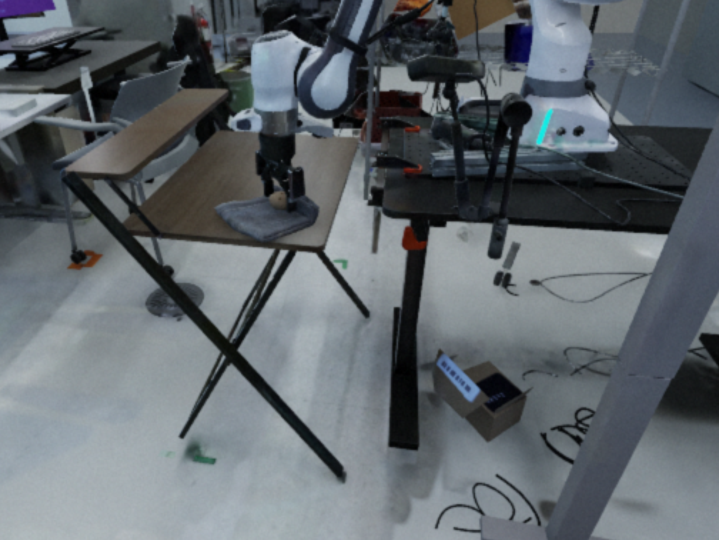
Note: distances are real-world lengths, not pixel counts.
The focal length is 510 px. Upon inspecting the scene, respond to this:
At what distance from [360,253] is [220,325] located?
741mm

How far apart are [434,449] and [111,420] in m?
0.95

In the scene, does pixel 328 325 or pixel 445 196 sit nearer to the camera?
pixel 445 196

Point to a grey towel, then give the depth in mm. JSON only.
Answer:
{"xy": [257, 209], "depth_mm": 1068}

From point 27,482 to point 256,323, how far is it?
0.85 meters

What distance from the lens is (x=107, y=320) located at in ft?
6.05

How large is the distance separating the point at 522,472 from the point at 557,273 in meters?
1.03

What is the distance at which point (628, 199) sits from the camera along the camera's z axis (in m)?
1.06

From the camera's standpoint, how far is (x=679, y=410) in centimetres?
165.5

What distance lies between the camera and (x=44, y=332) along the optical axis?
1773 millimetres

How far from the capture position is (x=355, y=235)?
8.023 feet

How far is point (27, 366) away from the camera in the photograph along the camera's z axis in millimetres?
1630

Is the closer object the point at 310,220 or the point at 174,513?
the point at 310,220

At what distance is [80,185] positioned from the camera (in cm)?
96.2

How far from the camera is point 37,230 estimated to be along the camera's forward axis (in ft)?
7.77

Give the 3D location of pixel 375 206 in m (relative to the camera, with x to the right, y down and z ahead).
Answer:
(0.033, -0.149, 1.190)

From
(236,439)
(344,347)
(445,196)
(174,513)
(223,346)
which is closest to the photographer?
(445,196)

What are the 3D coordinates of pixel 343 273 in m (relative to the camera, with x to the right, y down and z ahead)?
(-0.079, 0.013, 2.172)
